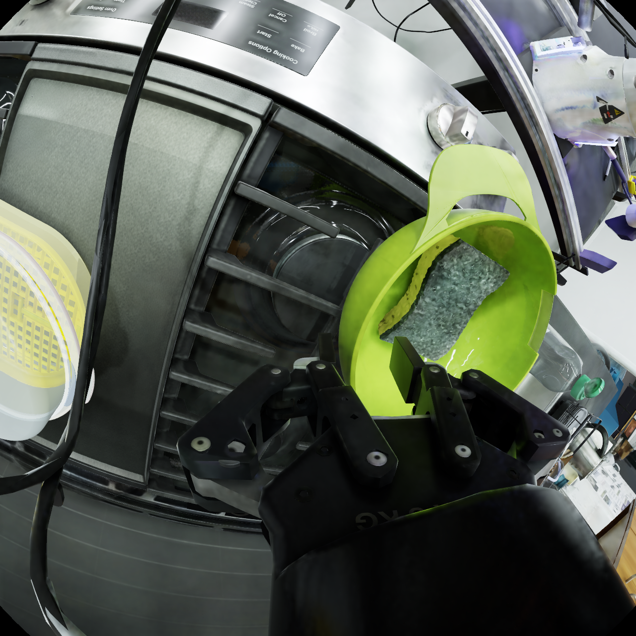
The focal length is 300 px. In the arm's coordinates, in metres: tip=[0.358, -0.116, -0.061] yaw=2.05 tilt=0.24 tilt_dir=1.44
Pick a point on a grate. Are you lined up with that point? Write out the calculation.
Grate: pixel (275, 125)
Going straight down, the gripper lands at: (344, 323)
Error right in the picture: about -0.045 m
Error up in the picture: about 0.133 m
Picture right, in the arm's axes = (cos(yaw), sin(yaw)) = (cos(2.05), sin(2.05)) = (-0.461, 0.887)
Picture up, in the arm's axes = (-sin(yaw), cos(yaw)) = (-0.887, -0.461)
Move = error right * picture right + error up * picture up = -0.045 * (-0.461, 0.887) + 0.133 * (-0.887, -0.461) = (-0.097, -0.101) m
Goal = tip + move = (0.358, -0.116) + (-0.097, -0.101) = (0.261, -0.217) m
Length of the move = sqrt((-0.097)^2 + (-0.101)^2) = 0.140 m
Lined up (within 0.02 m)? 0.140 >= 0.02, so no
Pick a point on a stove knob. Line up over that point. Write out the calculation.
Stove knob: pixel (441, 128)
Going straight down, the gripper lands at: (344, 323)
Error right in the picture: about 0.101 m
Error up in the picture: about 0.154 m
Picture right, in the arm's axes = (cos(yaw), sin(yaw)) = (cos(2.05), sin(2.05)) = (-0.461, 0.887)
Picture up, in the arm's axes = (-sin(yaw), cos(yaw)) = (-0.887, -0.461)
Move = error right * picture right + error up * picture up = 0.101 * (-0.461, 0.887) + 0.154 * (-0.887, -0.461) = (-0.183, 0.019) m
Goal = tip + move = (0.358, -0.116) + (-0.183, 0.019) = (0.175, -0.097) m
Length of the move = sqrt((-0.183)^2 + 0.019^2) = 0.184 m
Lined up to begin with (within 0.02 m)? 0.184 >= 0.02, so no
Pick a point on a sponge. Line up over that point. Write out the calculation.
Sponge: pixel (472, 277)
Going straight down, the gripper lands at: (344, 323)
Error right in the picture: about 0.100 m
Error up in the picture: about 0.035 m
Picture right, in the arm's axes = (cos(yaw), sin(yaw)) = (cos(2.05), sin(2.05)) = (-0.461, 0.887)
Picture up, in the arm's axes = (-sin(yaw), cos(yaw)) = (-0.887, -0.461)
Move = error right * picture right + error up * picture up = 0.100 * (-0.461, 0.887) + 0.035 * (-0.887, -0.461) = (-0.077, 0.073) m
Goal = tip + move = (0.358, -0.116) + (-0.077, 0.073) = (0.281, -0.043) m
Length of the move = sqrt((-0.077)^2 + 0.073^2) = 0.106 m
Lined up to begin with (within 0.02 m)? 0.106 >= 0.02, so no
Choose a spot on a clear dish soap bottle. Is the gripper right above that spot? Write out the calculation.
Clear dish soap bottle: pixel (553, 366)
Going straight down, the gripper lands at: (344, 323)
Error right in the picture: about 0.253 m
Error up in the picture: about -0.057 m
Picture right, in the arm's axes = (cos(yaw), sin(yaw)) = (cos(2.05), sin(2.05)) = (-0.461, 0.887)
Picture up, in the arm's axes = (-sin(yaw), cos(yaw)) = (-0.887, -0.461)
Move = error right * picture right + error up * picture up = 0.253 * (-0.461, 0.887) + (-0.057) * (-0.887, -0.461) = (-0.066, 0.251) m
Goal = tip + move = (0.358, -0.116) + (-0.066, 0.251) = (0.292, 0.135) m
Length of the move = sqrt((-0.066)^2 + 0.251^2) = 0.260 m
Lined up (within 0.02 m)? 0.260 >= 0.02, so no
